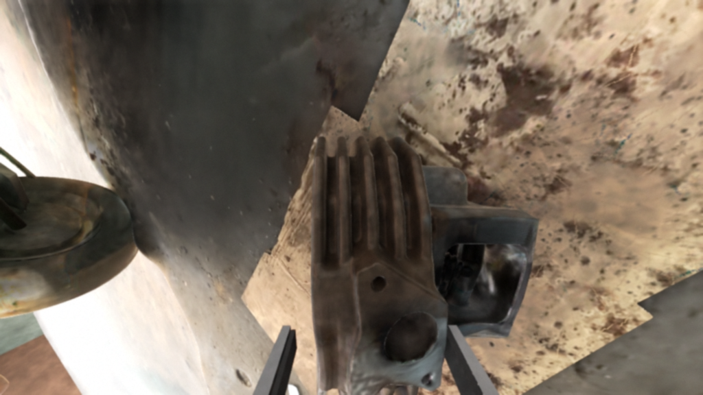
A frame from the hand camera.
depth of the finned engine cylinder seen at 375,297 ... 9.0 centimeters.
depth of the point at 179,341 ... 95.4 centimeters.
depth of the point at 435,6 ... 18.9 centimeters.
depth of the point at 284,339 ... 10.1 centimeters.
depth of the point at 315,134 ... 29.5 centimeters.
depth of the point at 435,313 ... 9.7 centimeters.
